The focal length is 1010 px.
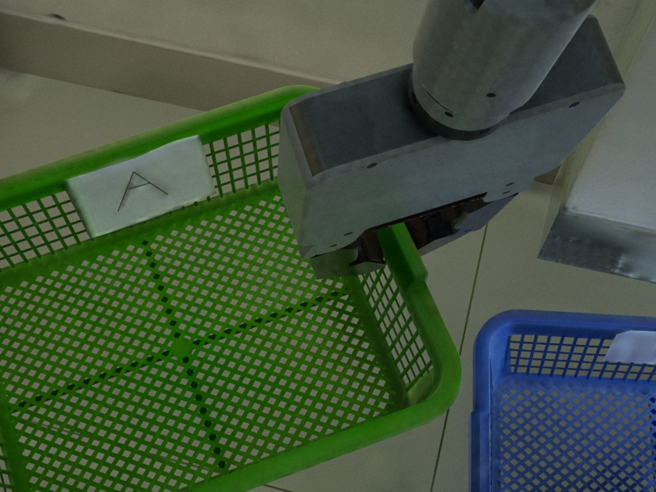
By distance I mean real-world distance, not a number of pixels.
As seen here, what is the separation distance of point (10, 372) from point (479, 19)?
21.08 inches

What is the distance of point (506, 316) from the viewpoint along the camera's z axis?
83.0 centimetres

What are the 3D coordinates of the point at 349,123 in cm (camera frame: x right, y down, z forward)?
(0.9, -5.3, 44.2)

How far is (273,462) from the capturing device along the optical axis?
2.045 ft

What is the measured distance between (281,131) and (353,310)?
1.052ft

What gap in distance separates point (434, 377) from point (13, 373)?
317 mm

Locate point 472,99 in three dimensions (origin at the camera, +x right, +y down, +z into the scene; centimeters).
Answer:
(5.5, -5.6, 38.9)

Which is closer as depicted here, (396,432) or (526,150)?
(526,150)

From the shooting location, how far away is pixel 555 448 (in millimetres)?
878

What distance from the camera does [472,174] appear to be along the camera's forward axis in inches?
20.41

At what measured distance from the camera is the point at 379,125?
44.2 centimetres

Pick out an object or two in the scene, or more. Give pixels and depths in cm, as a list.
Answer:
- green basket (158,175): 75.8 cm
- blue basket (490,353): 83.6 cm

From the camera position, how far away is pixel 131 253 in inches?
31.33

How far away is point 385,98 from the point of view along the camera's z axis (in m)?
0.446

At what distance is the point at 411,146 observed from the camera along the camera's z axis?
44.1cm

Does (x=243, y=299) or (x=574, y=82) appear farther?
(x=243, y=299)

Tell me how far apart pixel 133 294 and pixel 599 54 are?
0.439m

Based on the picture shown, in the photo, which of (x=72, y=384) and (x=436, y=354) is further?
(x=72, y=384)
